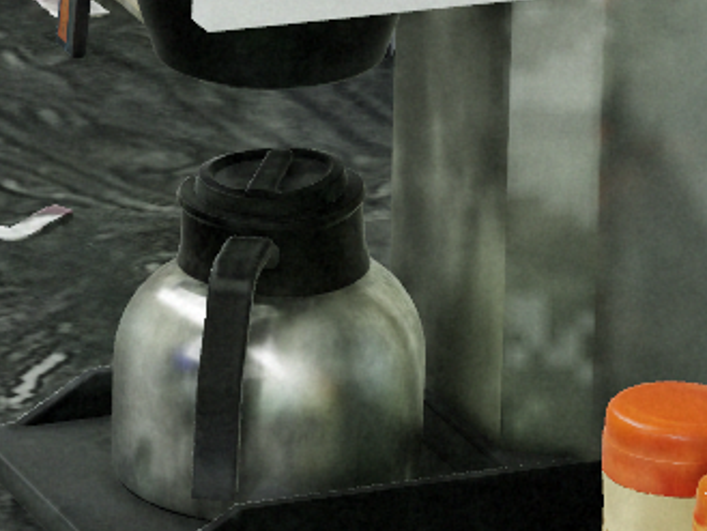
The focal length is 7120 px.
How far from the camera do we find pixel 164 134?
438.6 cm

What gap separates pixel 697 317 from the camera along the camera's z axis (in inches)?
148.25

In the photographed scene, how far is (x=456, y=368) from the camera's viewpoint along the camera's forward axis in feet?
12.55

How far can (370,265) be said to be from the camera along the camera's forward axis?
12.400ft

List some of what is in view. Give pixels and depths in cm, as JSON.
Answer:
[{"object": "silver thermos jug", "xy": [282, 340], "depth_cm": 371.4}]

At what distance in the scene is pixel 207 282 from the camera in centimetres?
373.7

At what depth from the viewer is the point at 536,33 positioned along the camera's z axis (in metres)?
3.70

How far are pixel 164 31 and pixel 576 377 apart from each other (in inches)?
11.37

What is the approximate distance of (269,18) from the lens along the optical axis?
3.12m

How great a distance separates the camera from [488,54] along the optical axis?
3.73 meters

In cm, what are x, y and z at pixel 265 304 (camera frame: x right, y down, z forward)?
(-4.6, 2.0, 372.4)

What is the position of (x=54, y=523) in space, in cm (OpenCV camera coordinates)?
(-15.7, 13.6, 375.1)
